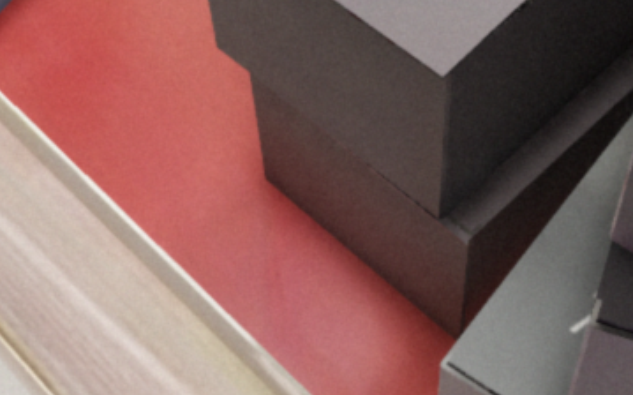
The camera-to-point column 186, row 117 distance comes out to 49 centimetres.
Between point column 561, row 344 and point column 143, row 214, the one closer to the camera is point column 561, row 344.
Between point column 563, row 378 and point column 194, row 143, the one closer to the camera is point column 563, row 378.
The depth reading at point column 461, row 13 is 32 centimetres.
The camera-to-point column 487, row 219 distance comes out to 37 centimetres.
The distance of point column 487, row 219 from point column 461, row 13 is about 8 centimetres.
